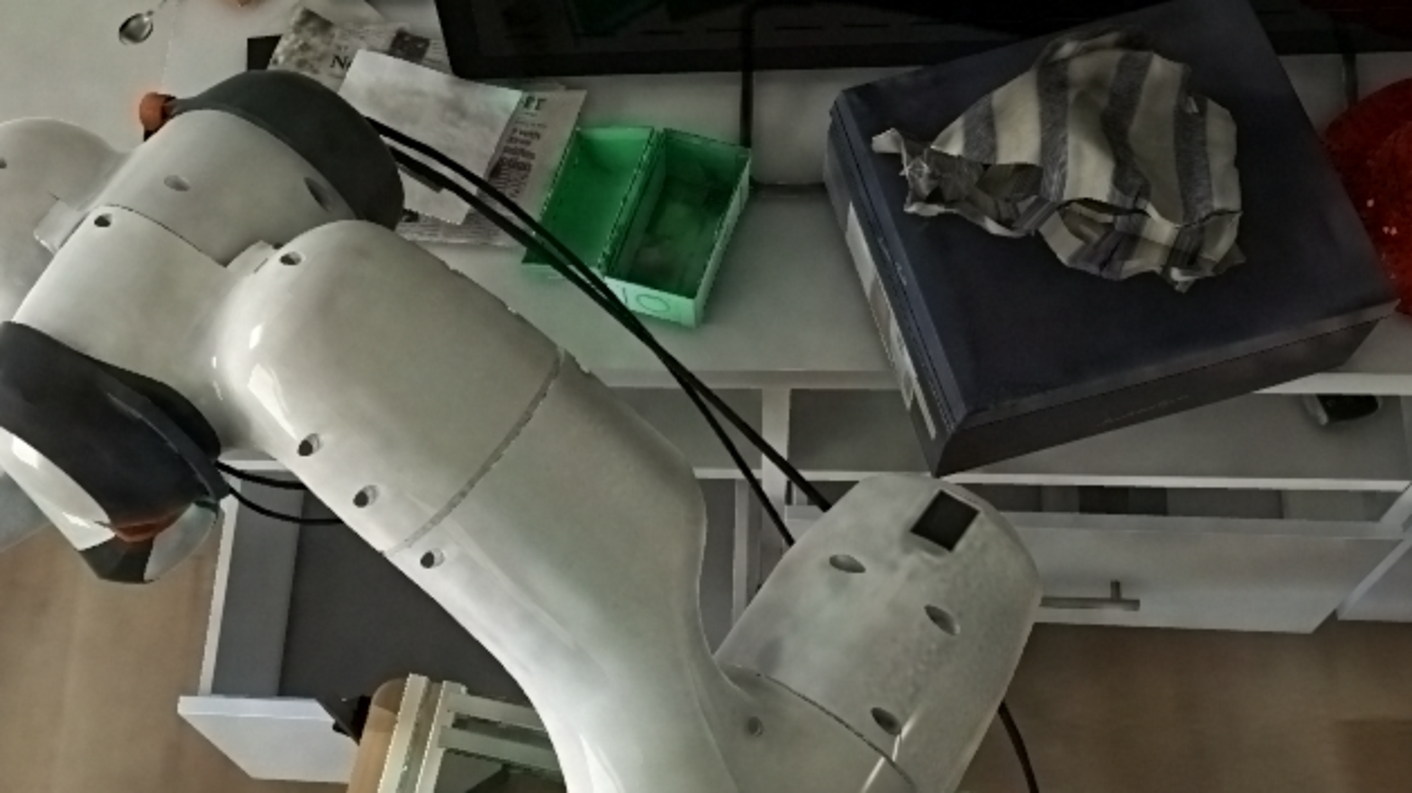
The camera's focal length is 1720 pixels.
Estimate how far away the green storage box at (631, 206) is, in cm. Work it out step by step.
True size ≈ 15.6 cm
Opposite edges: (555, 178), (728, 243)
Size in the image = √((728 - 555)² + (243 - 178)²) = 185 px
Distance = focal length × true size / size in the image = 1720 × 15.6 / 185 = 145.0 cm
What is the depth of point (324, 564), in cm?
184.0
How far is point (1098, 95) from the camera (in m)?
1.121
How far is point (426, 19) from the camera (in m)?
1.515
